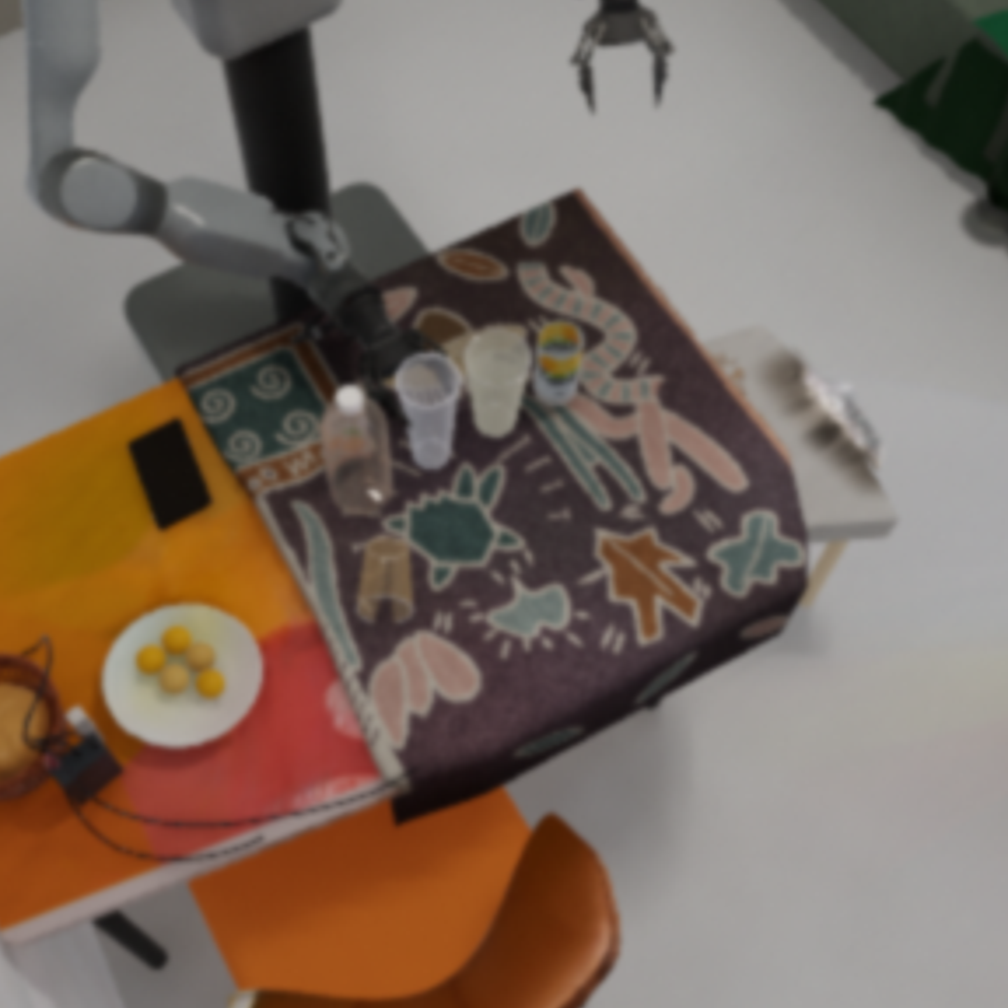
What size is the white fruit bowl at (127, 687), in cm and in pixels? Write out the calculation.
Physical span ≈ 20.0 cm
Edges: (101, 675), (261, 675)
Span in pixels = 261 − 101 = 160 px
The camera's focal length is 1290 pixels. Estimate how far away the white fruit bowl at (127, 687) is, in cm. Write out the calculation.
Distance = focal length × physical span / span in pixels = 1290 × 20.0 / 160 = 161.2 cm
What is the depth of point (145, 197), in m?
1.552
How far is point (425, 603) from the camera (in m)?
1.639
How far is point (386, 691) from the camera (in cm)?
158.1
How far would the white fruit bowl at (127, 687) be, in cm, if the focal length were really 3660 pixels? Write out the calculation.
Distance = focal length × physical span / span in pixels = 3660 × 20.0 / 160 = 457.5 cm
